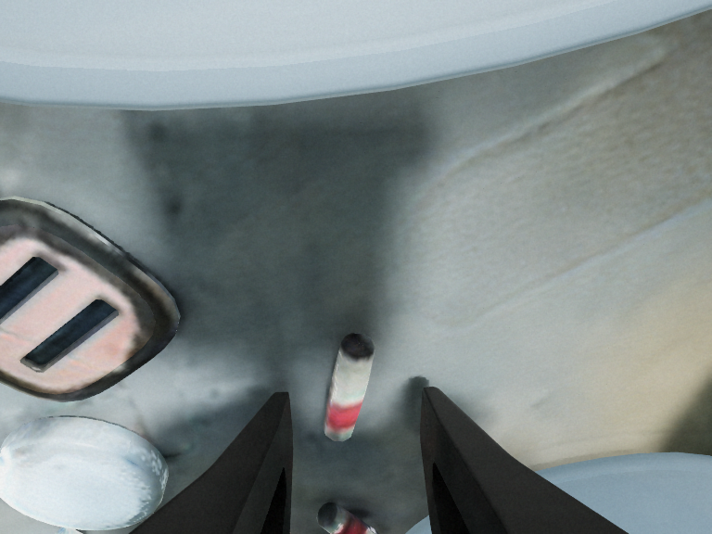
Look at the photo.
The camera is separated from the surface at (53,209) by nine centimetres.
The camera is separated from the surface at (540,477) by seven centimetres.
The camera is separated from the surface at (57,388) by eleven centimetres.
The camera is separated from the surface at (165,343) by eleven centimetres.
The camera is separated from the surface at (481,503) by seven centimetres.
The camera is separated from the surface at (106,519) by fourteen centimetres.
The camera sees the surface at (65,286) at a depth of ten centimetres.
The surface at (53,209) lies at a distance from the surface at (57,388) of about four centimetres.
